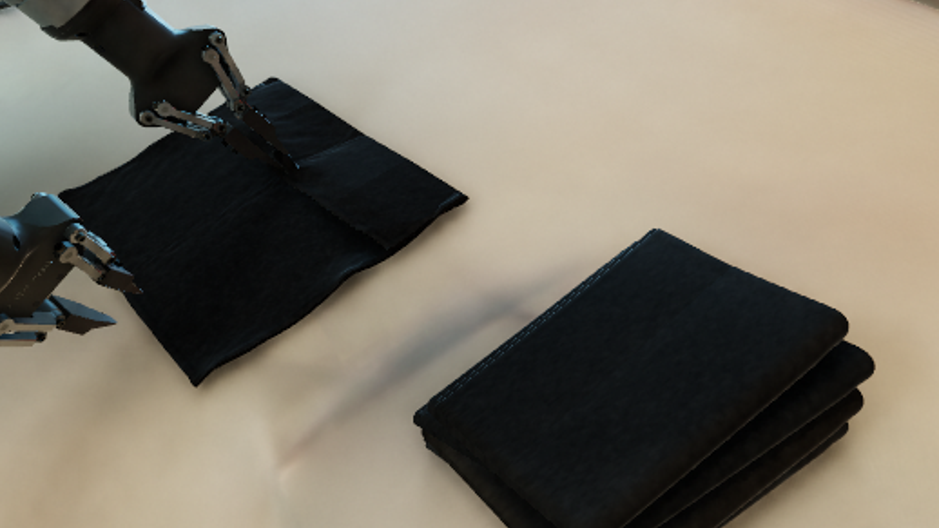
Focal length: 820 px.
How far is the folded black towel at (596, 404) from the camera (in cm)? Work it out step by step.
Physical span ~ 17.0 cm
Edge pixels: (504, 481), (753, 274)
Span in pixels = sqrt((753 - 504)**2 + (481 - 274)**2) = 324 px
Distance from the camera = focal length * physical span / span in pixels = 820 * 17.0 / 324 = 43.0 cm
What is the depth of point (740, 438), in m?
0.38
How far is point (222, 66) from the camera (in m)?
0.62
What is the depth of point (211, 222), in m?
0.66
